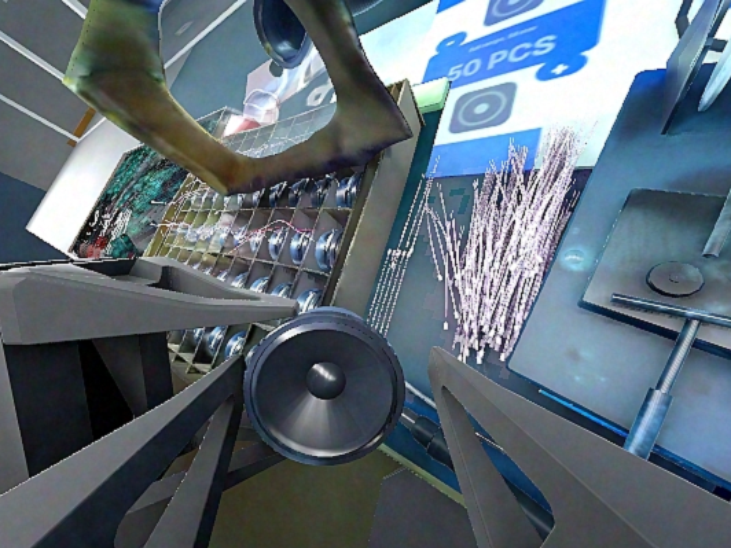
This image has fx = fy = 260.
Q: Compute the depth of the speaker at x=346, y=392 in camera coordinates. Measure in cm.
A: 10.4 cm.
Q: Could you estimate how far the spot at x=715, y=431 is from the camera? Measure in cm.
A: 11.6 cm.
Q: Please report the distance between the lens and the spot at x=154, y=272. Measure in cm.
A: 10.6 cm.
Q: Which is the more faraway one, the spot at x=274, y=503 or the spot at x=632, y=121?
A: The spot at x=274, y=503.
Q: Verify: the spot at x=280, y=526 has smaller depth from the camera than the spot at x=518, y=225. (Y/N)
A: N.
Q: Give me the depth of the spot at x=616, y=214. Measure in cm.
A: 15.4 cm.
